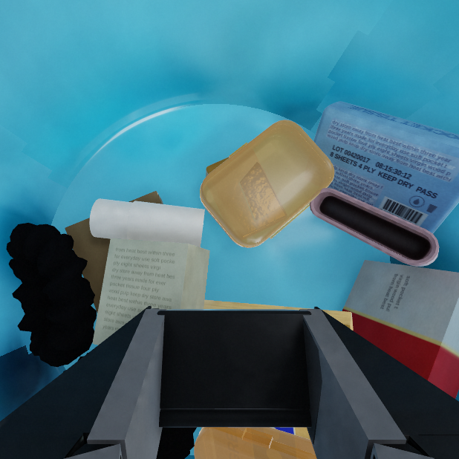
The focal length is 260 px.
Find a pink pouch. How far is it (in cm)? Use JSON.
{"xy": [348, 210], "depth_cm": 12.6}
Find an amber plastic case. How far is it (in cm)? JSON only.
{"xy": [261, 205], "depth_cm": 12.6}
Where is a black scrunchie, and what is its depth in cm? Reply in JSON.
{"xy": [53, 269], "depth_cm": 12.5}
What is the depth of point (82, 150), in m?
0.163
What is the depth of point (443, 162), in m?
0.114
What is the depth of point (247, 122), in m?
0.180
